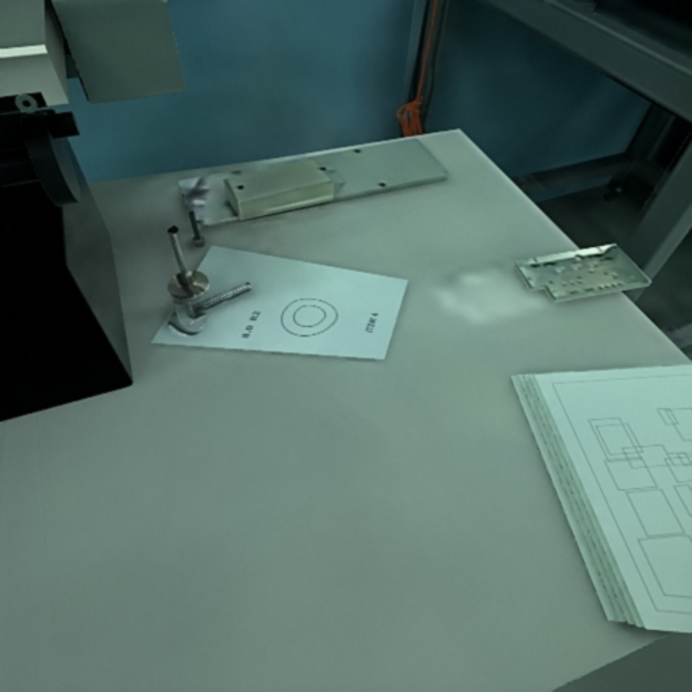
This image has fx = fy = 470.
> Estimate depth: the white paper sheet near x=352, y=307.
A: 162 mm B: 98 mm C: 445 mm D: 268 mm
C
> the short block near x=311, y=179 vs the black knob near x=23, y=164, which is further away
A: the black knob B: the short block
B
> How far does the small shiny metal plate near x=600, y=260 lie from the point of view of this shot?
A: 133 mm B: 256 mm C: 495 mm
C
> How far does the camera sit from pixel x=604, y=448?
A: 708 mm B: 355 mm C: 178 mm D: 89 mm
B
